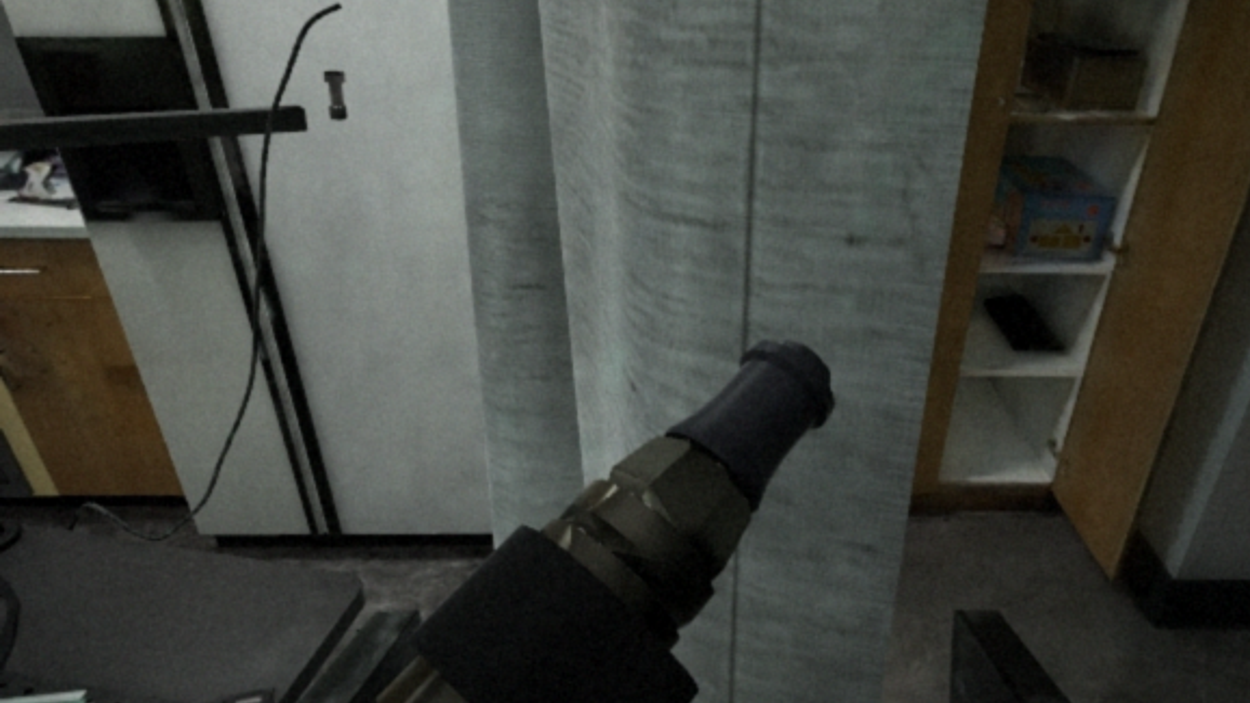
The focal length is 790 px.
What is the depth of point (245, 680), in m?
0.640
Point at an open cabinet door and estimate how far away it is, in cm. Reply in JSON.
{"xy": [1216, 96], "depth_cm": 149.3}
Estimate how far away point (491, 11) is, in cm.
31.9
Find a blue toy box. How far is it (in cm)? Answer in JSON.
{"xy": [1075, 204], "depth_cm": 182.2}
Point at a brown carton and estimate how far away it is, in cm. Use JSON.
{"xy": [1078, 83], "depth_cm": 168.4}
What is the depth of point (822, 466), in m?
0.165
